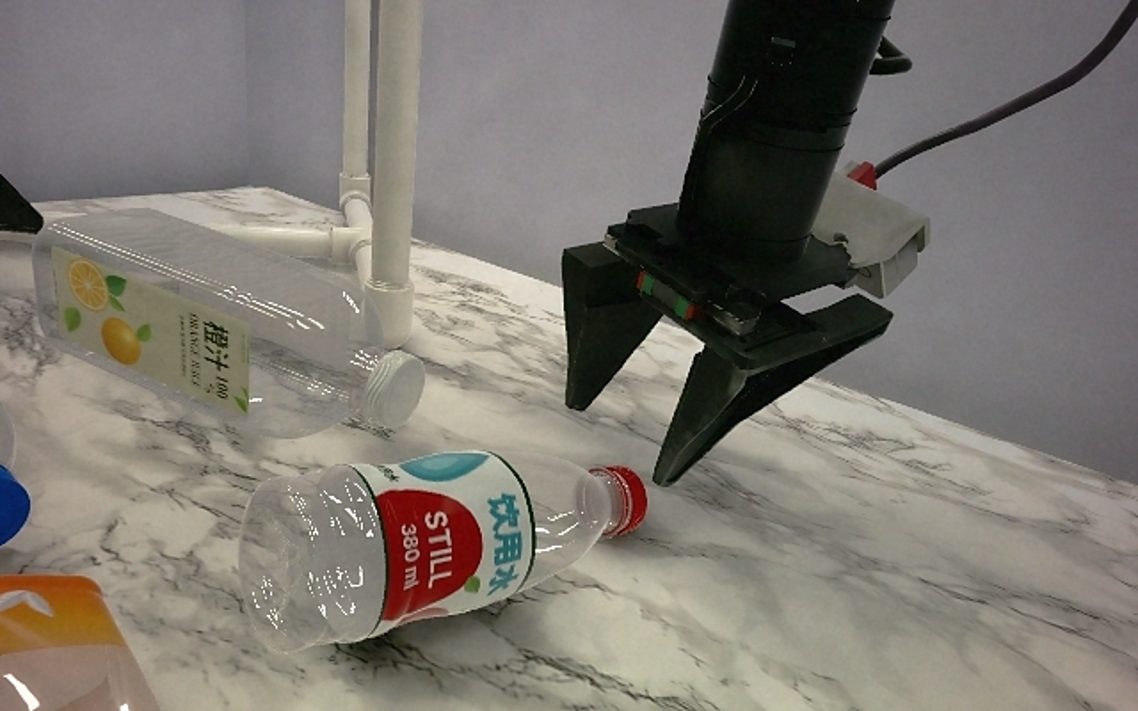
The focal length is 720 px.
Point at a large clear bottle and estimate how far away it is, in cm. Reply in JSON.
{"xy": [164, 317], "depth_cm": 36.4}
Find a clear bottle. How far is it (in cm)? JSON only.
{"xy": [351, 535], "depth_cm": 22.2}
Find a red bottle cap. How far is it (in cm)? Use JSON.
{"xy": [637, 505], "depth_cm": 33.2}
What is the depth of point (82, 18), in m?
0.726
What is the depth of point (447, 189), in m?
0.775
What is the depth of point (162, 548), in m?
0.293
